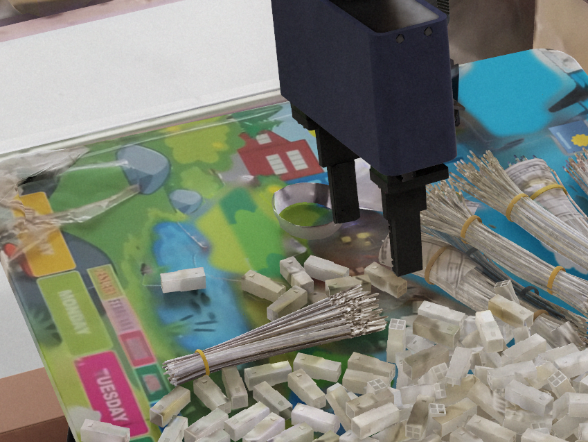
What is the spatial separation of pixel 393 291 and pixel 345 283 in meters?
0.029

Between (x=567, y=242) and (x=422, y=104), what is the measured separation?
175 millimetres

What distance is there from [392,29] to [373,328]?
21.4 cm

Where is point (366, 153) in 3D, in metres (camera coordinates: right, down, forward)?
(0.040, -0.037, 1.519)

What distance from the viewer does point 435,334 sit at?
5.191 ft

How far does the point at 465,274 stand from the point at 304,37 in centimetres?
17.8

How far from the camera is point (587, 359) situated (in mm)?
1548

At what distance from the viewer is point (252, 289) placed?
1.647 m

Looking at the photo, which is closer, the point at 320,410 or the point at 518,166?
the point at 320,410

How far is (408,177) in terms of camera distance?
1508 mm

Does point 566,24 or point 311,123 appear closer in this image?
point 311,123

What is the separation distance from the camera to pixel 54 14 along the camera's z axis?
3298 mm

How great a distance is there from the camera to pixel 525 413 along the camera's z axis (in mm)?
1509

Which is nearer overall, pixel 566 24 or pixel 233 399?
pixel 233 399

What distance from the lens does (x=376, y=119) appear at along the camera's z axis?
1.493 m

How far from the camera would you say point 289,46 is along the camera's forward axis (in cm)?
158.6

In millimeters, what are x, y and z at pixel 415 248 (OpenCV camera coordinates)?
(69, 15, 1561)

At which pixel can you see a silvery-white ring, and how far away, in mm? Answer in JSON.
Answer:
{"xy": [305, 194], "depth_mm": 1714}
